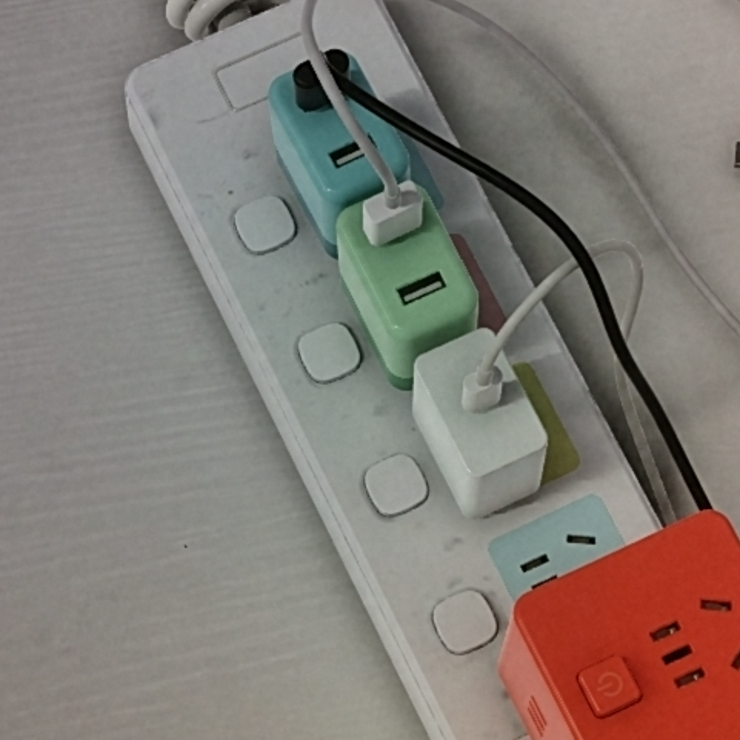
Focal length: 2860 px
Input: Depth of the white charging cable at column 377, row 162 from the viewer?
[a] 69 centimetres
[b] 40 centimetres
Output: a
Input: What is the distance between the camera and point column 713, row 410?
[a] 177 centimetres
[b] 80 centimetres
Output: b
Input: I'd like the distance from the camera to the white usb connector at column 382, row 226.
[a] 157 centimetres
[b] 73 centimetres
[c] 34 centimetres
Output: b
Input: What is the Euclidean distance between the red cube plug adapter at column 714, row 682 and point column 0, row 670?
[a] 6 centimetres
[b] 21 centimetres
[c] 3 centimetres
[d] 11 centimetres
Output: b
Input: How distant is point column 243, row 26 from the white plug at column 480, row 470?
[a] 31 centimetres
[b] 16 centimetres
[c] 9 centimetres
Output: b
Input: What distance separates the white plug at column 480, row 470 from the camera?
[a] 151 centimetres
[b] 35 centimetres
[c] 314 centimetres
[d] 73 centimetres
Output: d
